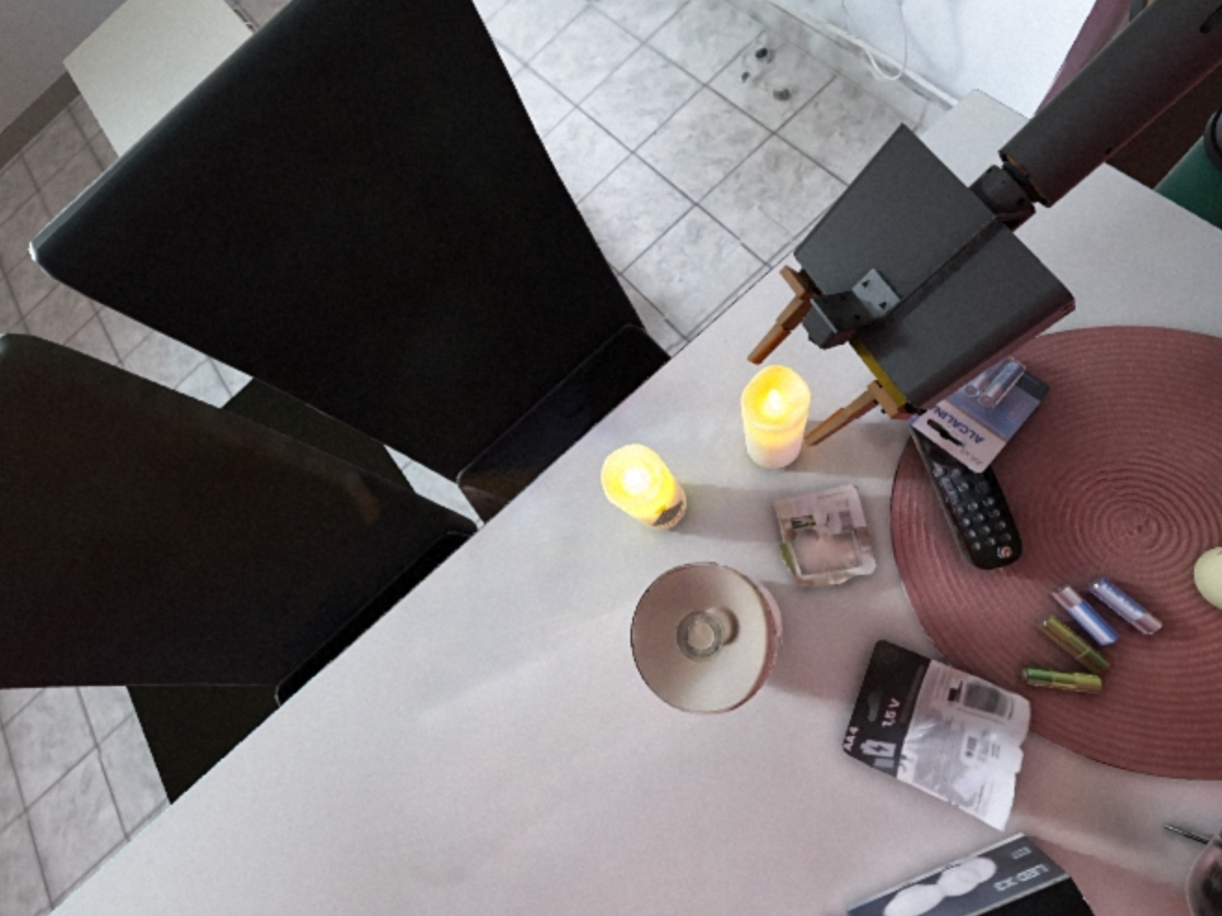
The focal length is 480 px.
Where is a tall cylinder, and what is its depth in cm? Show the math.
Position in the image: (718, 666)
Edges: (636, 604), (771, 672)
Span in the image = √((771 − 636)² + (672 − 604)²) = 151 px
Actual span ≈ 7.8 cm
Depth = focal length × actual span / span in the image = 480 × 7.8 / 151 = 24.8 cm
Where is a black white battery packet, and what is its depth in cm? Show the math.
Position in the image: (967, 757)
Edges: (919, 788), (966, 673)
Span in the image = √((966 − 919)² + (788 − 673)²) = 124 px
Actual span ≈ 9.7 cm
Depth = focal length × actual span / span in the image = 480 × 9.7 / 124 = 37.5 cm
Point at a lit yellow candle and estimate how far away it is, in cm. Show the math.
Position in the image: (768, 425)
Edges: (743, 417), (806, 417)
Span in the image = 806 − 743 = 63 px
Actual span ≈ 4.7 cm
Depth = focal length × actual span / span in the image = 480 × 4.7 / 63 = 35.8 cm
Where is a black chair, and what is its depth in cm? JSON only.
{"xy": [432, 191], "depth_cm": 61.6}
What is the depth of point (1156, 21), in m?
0.211
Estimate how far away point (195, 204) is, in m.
0.496
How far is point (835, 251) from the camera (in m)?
0.308
